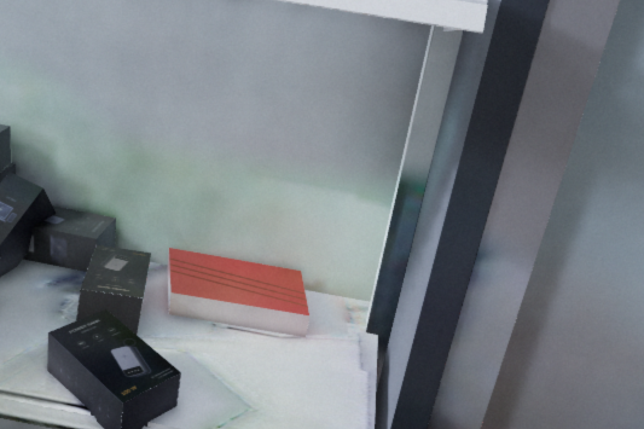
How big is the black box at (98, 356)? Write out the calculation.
Real span: about 19.1 cm
Edge pixels: (67, 325), (158, 416)
Span in the image = sqrt((158 - 67)^2 + (416 - 325)^2) = 129 px
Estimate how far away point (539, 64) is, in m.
0.774
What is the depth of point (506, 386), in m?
0.949
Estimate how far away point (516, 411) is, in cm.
96.2
